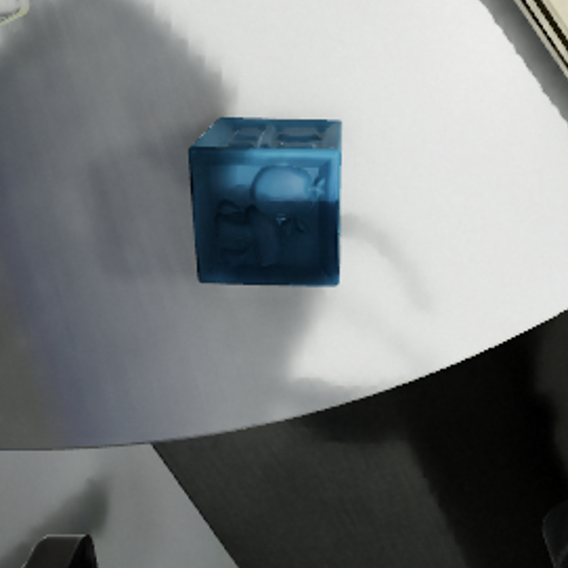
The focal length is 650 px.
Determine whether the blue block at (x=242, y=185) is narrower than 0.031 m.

no

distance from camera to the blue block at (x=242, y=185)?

about 0.237 m

